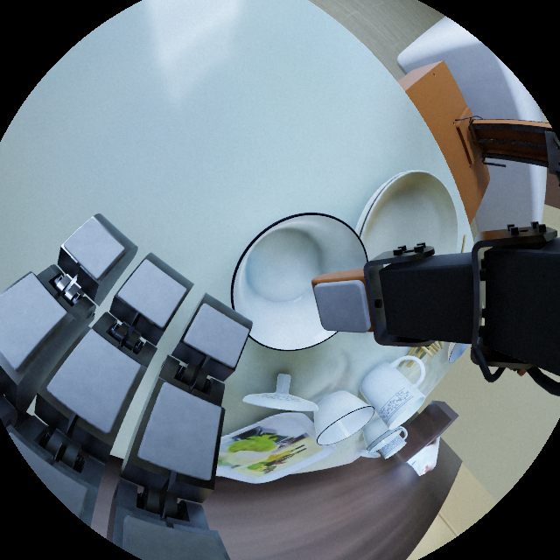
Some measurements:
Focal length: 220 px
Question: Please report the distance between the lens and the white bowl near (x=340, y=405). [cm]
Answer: 28.6 centimeters

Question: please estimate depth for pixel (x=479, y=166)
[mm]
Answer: 519 millimeters

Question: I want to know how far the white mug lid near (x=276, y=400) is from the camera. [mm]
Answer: 204 millimeters

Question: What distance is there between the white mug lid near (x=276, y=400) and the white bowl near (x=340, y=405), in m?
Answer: 0.144 meters

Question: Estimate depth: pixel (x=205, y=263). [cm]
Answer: 18.0 centimeters

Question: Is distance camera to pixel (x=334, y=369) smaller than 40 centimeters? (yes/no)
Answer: Yes

